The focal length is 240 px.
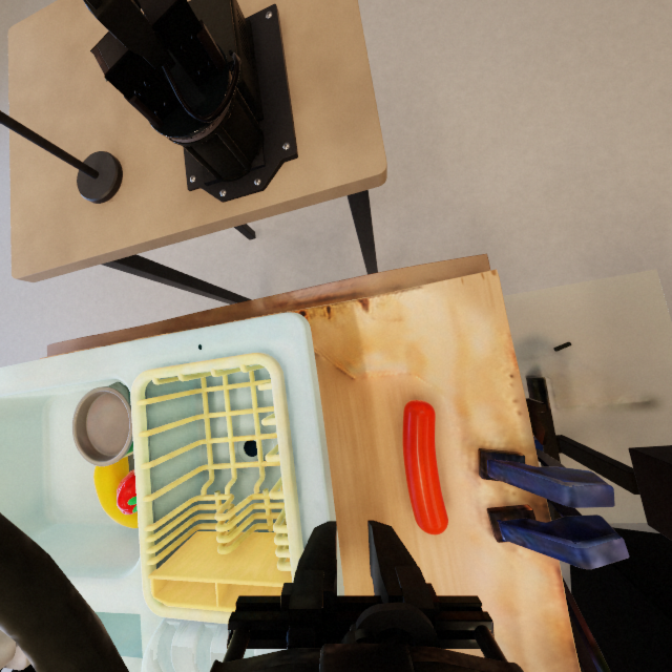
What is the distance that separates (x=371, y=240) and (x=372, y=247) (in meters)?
0.035

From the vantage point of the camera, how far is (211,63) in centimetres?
22.5

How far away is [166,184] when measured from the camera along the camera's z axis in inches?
13.37

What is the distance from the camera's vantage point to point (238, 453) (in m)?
0.241

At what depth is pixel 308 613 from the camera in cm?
8.9

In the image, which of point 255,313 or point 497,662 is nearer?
point 497,662

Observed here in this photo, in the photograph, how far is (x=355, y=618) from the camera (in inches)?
3.64

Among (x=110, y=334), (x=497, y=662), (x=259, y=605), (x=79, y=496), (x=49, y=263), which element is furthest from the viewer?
(x=49, y=263)

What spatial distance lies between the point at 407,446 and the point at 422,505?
0.154 ft

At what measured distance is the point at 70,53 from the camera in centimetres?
39.9

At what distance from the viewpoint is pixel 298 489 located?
17.1cm

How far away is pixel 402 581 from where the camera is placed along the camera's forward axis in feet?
0.321

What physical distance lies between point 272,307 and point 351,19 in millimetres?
364

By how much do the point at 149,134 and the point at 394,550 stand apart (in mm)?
544

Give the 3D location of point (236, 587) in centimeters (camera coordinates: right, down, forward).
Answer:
(-7.3, 18.6, 18.1)

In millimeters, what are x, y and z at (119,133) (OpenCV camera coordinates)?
(-323, -301, 364)

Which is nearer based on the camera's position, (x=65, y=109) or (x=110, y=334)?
(x=110, y=334)
